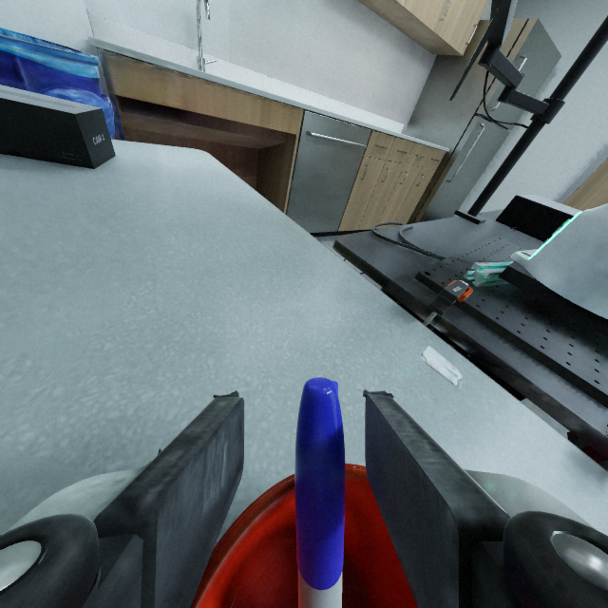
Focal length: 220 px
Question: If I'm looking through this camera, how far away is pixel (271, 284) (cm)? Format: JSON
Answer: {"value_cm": 26.5}

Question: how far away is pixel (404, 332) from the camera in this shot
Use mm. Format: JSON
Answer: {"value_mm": 256}

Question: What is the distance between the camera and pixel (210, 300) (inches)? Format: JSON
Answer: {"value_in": 8.8}

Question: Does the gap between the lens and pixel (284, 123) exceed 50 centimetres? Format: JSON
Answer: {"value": true}

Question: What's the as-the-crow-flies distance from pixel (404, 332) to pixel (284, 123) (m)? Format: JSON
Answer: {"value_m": 1.525}

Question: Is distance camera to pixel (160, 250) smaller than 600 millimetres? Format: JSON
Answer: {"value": true}

